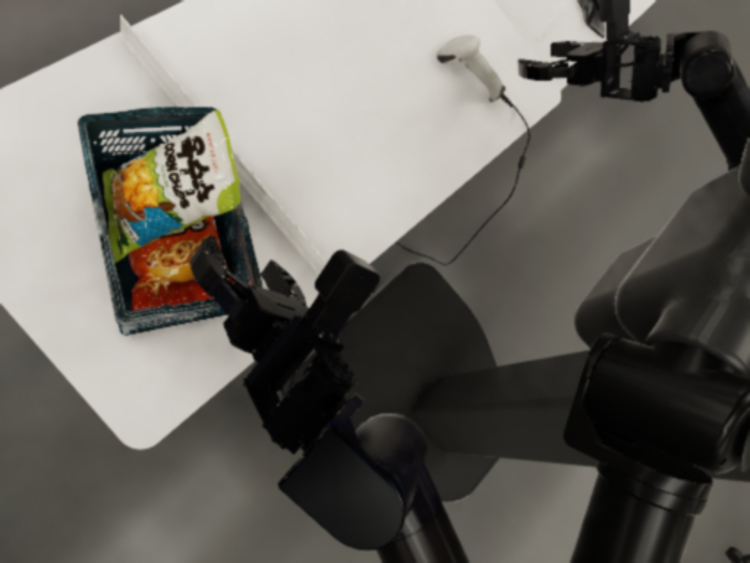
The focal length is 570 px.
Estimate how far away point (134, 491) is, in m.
1.524
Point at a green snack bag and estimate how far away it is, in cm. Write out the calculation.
Location: (197, 182)
Opposite edges: (150, 150), (185, 227)
Size in the image = sqrt((185 - 150)**2 + (227 - 150)**2) = 85 px
Physical size ~ 12.7 cm
Distance = focal length * physical size / size in the image = 570 * 12.7 / 85 = 85.2 cm
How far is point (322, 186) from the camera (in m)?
1.089
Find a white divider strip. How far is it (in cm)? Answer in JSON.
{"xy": [287, 222], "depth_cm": 101.5}
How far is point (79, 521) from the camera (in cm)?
146.5
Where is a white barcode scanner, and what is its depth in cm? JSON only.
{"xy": [456, 49], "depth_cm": 120.4}
